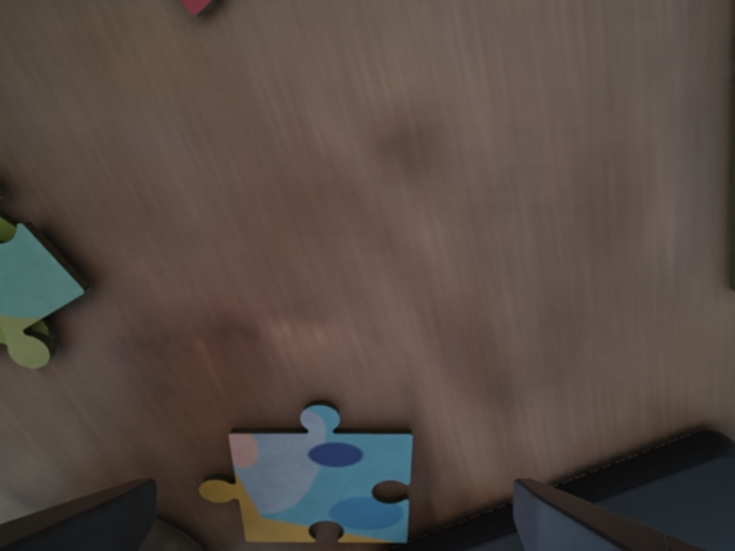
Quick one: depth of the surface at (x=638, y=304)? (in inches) About 4 inches from the camera.
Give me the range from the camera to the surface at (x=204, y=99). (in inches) Looks like 4 inches.
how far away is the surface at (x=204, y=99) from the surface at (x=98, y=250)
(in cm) I get 5 centimeters.
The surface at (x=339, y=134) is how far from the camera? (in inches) Looks like 4 inches.
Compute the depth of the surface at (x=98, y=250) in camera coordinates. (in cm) It's about 11 centimeters away.
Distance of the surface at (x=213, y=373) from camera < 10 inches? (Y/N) Y
